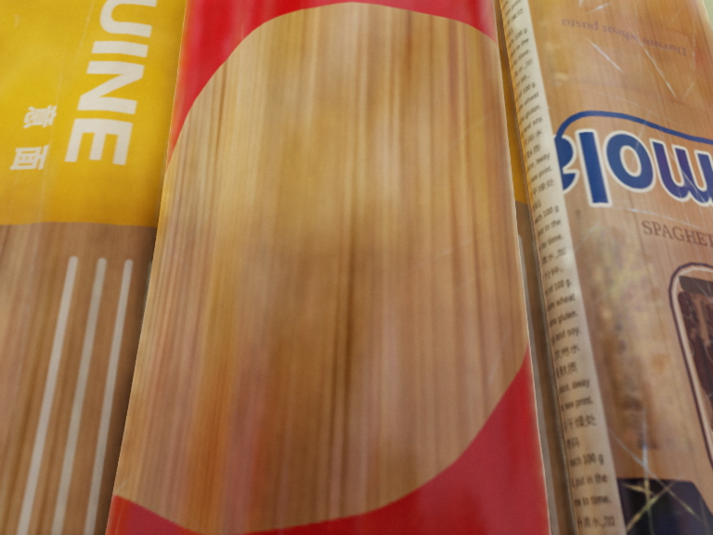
[request] distance camera pixel (656, 347)
Reply in plain English.
[reply] Looks like 128 mm.
[request] How far is pixel (352, 196) from where the picture was taken? Reply in plain English.
[reply] The depth is 118 mm.
[request] Depth of pixel (58, 469) from the viewer? Reply in plain English.
[reply] 124 mm, roughly.
[request] Can you tell how far pixel (103, 404) is from the camera? Reply in plain English.
[reply] Depth: 131 mm.
[request] How far is pixel (656, 347) to pixel (58, 469)? Reply in plain English.
[reply] They're about 123 mm apart.
[request] Which object, pixel (706, 118) or pixel (246, 360), has more distance to the camera? Reply in plain English.
[reply] Pixel (706, 118) sits farther back.
